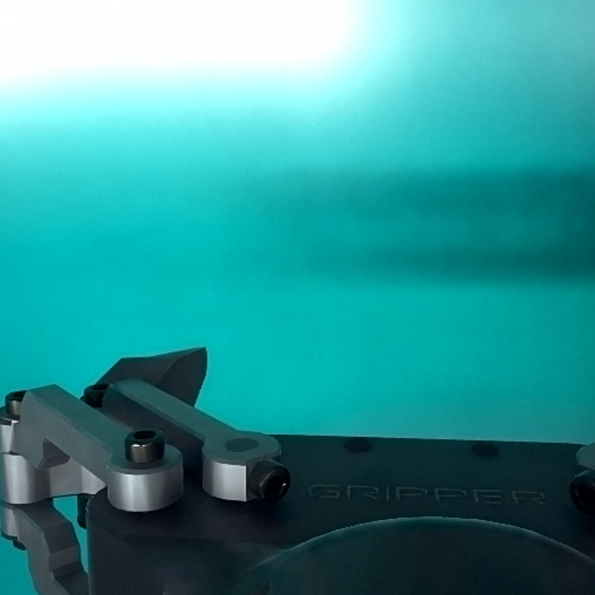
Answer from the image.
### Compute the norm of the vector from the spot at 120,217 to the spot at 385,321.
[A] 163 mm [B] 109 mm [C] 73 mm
B

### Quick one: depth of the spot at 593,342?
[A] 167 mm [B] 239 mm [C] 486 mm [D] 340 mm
D

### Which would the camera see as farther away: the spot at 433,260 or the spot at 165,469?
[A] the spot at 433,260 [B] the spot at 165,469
A

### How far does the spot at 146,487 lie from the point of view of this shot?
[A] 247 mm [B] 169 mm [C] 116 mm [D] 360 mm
C

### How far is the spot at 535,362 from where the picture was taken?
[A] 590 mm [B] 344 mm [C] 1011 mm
B

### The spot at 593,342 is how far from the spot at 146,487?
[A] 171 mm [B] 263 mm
B

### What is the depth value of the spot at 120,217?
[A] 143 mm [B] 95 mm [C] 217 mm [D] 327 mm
D

